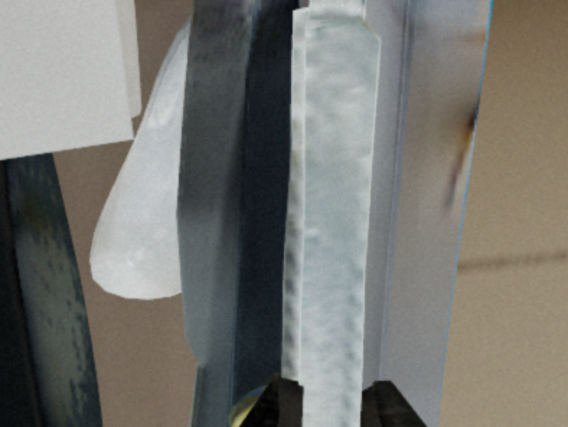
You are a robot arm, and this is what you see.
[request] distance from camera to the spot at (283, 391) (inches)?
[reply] It's about 5.2 inches away.
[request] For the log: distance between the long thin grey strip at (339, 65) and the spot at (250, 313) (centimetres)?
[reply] They're about 6.7 centimetres apart.
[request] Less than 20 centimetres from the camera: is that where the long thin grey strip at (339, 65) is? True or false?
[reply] True.
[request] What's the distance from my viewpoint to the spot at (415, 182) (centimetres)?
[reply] Depth: 13.0 centimetres.
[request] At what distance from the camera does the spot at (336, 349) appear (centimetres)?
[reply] Maybe 13.3 centimetres.
